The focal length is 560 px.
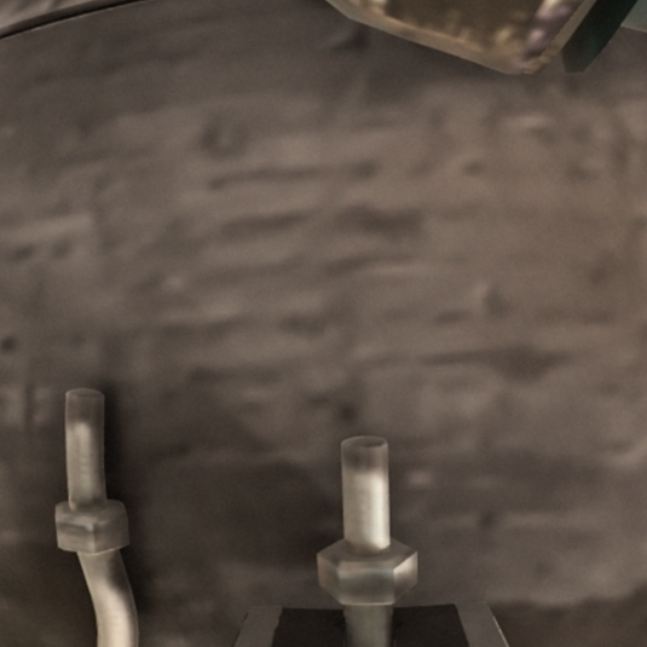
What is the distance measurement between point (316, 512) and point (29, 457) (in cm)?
5.4

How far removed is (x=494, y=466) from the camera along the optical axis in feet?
0.288

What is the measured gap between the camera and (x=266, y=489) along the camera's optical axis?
0.297ft

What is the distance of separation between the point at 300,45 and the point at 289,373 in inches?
2.24

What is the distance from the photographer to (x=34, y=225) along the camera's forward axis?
0.095 m

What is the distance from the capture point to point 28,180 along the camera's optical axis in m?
0.095

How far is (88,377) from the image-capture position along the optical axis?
0.306 ft

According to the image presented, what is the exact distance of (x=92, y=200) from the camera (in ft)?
0.307

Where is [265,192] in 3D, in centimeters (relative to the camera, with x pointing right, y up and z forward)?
(-1.0, 2.1, 9.1)

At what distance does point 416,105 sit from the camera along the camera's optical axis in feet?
0.294

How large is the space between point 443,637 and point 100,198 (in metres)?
0.088

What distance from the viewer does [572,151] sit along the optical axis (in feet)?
0.287

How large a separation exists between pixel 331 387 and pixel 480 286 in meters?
0.029

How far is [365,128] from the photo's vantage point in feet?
0.296

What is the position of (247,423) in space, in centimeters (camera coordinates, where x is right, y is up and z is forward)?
(-1.3, -1.6, 9.1)

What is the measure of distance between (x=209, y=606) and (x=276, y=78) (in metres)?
0.094

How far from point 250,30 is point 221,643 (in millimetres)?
111

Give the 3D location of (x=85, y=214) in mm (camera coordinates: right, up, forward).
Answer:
(-43, 19, 94)
